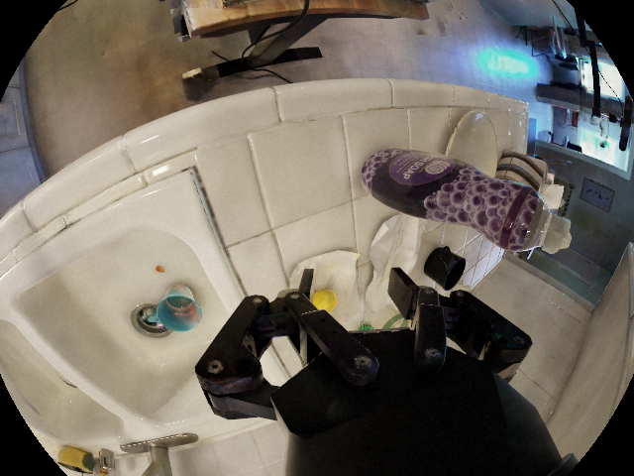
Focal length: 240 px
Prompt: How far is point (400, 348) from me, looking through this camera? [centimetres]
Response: 8.3 cm

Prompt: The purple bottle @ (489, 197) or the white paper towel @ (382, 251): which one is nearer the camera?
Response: the purple bottle

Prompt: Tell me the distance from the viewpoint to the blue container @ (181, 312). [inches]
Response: 17.5 in

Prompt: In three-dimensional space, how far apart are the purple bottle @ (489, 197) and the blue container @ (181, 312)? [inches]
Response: 21.9 in

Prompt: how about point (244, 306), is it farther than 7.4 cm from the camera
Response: yes

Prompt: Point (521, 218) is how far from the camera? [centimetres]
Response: 12.8 cm

